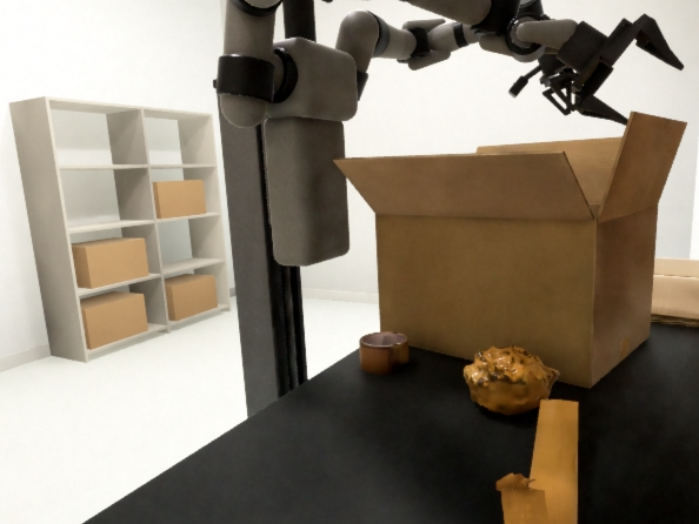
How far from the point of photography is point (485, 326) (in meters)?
0.859

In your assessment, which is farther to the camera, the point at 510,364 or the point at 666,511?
the point at 510,364

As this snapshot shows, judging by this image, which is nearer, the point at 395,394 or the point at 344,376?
the point at 395,394

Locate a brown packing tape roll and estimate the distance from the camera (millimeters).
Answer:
(373,348), 849 millimeters

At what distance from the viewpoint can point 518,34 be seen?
0.730 m

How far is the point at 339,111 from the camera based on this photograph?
1.019 meters

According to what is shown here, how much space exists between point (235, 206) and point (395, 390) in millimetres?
545

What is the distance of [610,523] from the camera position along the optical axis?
467 mm

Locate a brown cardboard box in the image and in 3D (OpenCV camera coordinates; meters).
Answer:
(510,270), at (0.253, 0.014, 0.812)

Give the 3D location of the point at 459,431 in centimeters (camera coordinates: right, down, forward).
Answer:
(14.0, 21.5, 65.2)

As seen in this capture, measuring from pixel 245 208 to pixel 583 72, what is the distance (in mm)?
679

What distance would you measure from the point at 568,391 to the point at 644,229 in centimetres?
32.6

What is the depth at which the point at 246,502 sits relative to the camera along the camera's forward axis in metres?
0.536

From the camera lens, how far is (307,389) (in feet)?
2.664

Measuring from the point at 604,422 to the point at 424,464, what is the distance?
0.252 metres

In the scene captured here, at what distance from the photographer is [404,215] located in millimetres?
945

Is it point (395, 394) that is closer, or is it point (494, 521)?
point (494, 521)

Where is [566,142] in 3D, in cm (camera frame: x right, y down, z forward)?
(45.4, -24.9, 108.1)

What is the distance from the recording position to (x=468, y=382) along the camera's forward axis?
0.703 metres
